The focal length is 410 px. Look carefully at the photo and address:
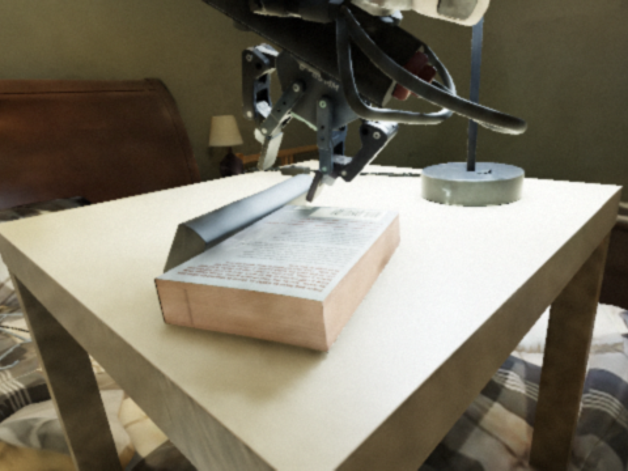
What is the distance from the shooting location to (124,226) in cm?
46.4

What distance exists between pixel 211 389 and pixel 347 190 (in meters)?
0.41

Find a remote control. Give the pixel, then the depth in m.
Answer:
(209, 229), 0.287 m

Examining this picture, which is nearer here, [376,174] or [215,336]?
[215,336]

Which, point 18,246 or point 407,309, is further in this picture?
point 18,246

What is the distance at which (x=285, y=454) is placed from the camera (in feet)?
0.50

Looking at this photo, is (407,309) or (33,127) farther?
(33,127)

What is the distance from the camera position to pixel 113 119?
202.4 centimetres

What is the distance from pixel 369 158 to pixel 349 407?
204mm

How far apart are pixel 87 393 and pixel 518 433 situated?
2.241 feet

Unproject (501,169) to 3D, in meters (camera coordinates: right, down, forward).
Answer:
(0.228, -0.080, 0.487)

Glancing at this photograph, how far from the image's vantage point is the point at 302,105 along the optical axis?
33.2 centimetres

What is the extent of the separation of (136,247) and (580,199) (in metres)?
0.47

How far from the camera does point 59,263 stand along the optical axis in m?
0.36

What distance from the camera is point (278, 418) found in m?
0.17

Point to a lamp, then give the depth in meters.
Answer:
(491, 175), 0.456 meters

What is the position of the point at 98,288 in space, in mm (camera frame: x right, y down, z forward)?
(-158, 39, 308)

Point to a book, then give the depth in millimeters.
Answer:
(289,287), 215 millimeters

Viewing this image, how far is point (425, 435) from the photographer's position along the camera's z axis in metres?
0.20

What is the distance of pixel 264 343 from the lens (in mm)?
223
